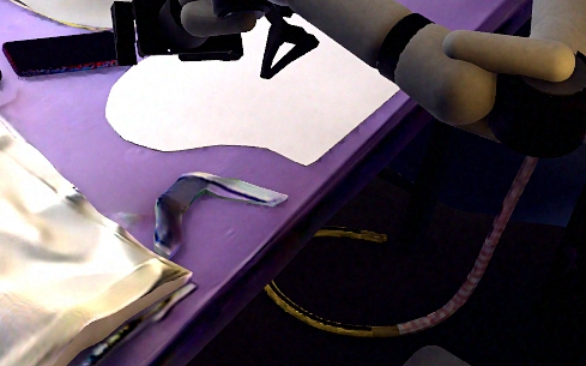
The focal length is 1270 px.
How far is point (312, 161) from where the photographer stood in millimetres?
1615

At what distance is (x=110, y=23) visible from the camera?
1769 mm

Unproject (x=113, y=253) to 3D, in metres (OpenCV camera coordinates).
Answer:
(-0.199, 0.078, 1.400)

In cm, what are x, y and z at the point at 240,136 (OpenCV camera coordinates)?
(-6.8, -6.0, 162.7)

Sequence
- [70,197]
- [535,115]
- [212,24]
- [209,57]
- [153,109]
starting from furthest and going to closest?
[153,109] → [70,197] → [209,57] → [212,24] → [535,115]

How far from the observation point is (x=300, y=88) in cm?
173.6

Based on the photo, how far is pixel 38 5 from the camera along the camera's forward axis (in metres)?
1.765

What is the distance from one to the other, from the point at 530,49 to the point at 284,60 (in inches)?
20.80

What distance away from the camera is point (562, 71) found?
1049 mm

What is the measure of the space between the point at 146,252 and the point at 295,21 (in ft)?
1.897

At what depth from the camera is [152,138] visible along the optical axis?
1.588 metres

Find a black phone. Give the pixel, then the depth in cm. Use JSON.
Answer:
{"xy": [66, 60], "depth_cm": 167.2}

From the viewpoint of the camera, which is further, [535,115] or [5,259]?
[5,259]

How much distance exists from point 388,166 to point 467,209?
210 mm

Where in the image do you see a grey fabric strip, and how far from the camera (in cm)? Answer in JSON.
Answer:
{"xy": [168, 205], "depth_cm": 147.8}

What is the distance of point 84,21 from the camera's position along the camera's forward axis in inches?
69.32

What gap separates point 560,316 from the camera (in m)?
2.511

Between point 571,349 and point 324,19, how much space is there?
154.4cm

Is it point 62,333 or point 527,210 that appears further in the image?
point 527,210
